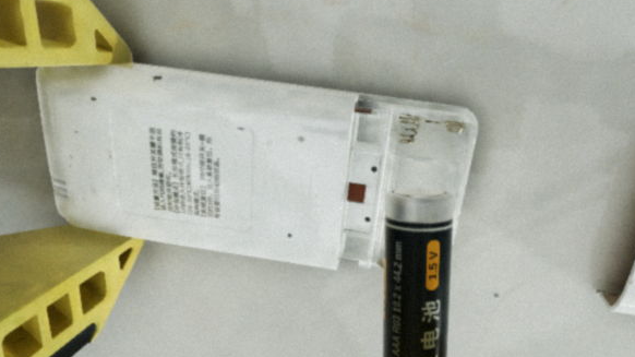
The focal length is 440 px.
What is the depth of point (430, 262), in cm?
6.2
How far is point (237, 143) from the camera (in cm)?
12.3
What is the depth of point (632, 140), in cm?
12.7
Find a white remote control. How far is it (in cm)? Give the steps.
Pixel: (170, 141)
Opposite edges: (236, 254), (259, 79)
Span in pixels = √((259 - 236)² + (254 - 79)²) = 177 px
Physical span ≈ 5.4 cm
Distance from the camera = focal length × physical span / span in pixels = 440 × 5.4 / 177 = 13.4 cm
